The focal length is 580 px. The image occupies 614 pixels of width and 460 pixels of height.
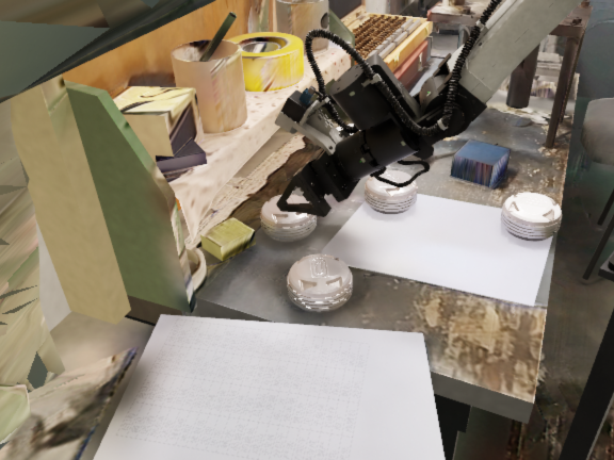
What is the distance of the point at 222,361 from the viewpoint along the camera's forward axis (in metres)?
0.663

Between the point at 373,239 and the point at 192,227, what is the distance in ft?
0.923

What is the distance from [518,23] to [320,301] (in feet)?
1.258

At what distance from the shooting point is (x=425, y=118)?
0.664 meters

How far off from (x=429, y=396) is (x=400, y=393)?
0.099ft

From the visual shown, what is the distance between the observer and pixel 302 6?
0.961 metres

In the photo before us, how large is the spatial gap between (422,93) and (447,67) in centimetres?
4.1

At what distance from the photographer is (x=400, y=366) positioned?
63.8 centimetres

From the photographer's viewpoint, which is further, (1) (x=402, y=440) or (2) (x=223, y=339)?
(2) (x=223, y=339)

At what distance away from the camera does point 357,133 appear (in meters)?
0.737

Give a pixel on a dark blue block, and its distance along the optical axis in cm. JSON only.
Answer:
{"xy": [474, 164], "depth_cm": 93.9}

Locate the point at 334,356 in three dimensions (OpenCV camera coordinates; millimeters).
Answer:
(31, 144, 657)

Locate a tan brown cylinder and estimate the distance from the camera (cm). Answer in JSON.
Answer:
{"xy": [212, 71], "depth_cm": 72.2}

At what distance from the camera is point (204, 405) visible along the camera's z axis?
62.0 cm

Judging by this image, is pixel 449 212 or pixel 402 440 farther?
pixel 449 212

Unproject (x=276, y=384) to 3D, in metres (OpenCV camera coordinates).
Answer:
(-0.033, 0.170, 0.633)

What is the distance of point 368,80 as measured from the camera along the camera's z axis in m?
0.659

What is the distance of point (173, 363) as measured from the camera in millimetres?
666

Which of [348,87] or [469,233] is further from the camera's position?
[469,233]
